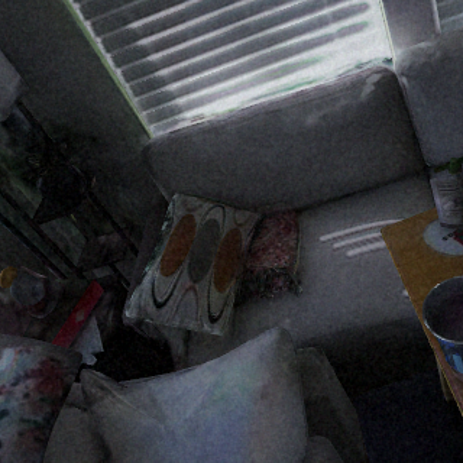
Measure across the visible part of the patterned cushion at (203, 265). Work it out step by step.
True size ≈ 27.6 cm
Edges: (153, 251), (240, 276)
Size in the image = √((240 - 153)² + (276 - 251)²) = 91 px
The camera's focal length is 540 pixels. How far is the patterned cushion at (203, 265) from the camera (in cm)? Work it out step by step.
Distance = focal length · true size / size in the image = 540 · 27.6 / 91 = 163.8 cm
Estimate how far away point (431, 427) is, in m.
1.222
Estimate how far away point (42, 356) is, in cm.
136.2
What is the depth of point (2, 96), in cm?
170.1
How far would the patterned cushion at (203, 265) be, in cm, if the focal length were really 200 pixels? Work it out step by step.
Distance = focal length · true size / size in the image = 200 · 27.6 / 91 = 60.7 cm
